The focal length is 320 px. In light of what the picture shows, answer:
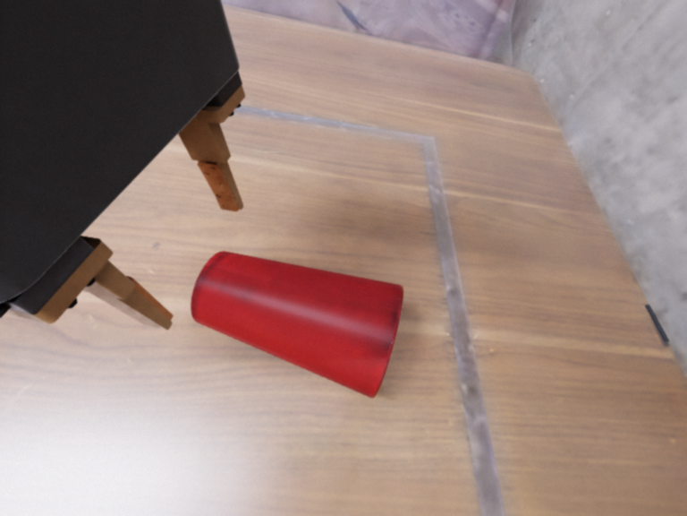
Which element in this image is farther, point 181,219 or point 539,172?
point 539,172

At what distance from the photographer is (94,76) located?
88 mm

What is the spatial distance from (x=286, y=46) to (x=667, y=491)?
0.652 meters

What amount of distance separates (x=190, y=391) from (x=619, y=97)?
0.578 metres

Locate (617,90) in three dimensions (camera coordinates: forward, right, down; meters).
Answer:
(0.411, 0.352, -0.214)

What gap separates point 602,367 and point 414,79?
1.481 ft

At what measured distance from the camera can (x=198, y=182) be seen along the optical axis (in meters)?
0.325

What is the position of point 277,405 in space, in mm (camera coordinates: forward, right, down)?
(233, -48, 107)

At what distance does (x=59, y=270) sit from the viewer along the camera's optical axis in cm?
9.1

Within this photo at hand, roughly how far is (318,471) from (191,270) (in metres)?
0.184

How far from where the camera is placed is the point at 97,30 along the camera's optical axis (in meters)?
0.087

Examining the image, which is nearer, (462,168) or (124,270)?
(124,270)

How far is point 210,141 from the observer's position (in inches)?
6.37

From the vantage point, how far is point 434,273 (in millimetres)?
316

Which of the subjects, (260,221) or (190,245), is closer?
(190,245)

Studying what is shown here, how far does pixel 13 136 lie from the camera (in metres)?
0.073

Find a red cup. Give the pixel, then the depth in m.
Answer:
(351, 329), 0.195 m

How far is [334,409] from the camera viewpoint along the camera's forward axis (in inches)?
9.35
